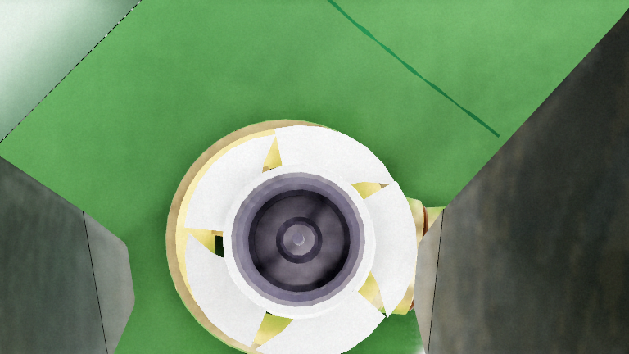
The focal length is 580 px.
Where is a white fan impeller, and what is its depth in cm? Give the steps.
Position in the image: (298, 272)
Edge pixels: (187, 239), (415, 239)
Apparent span = 415 − 187 = 228 px
Physical span ≈ 4.3 cm
Distance = focal length × physical span / apparent span = 580 × 4.3 / 228 = 10.9 cm
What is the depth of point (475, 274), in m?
0.064
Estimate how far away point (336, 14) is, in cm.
14.5
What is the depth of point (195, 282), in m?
0.106
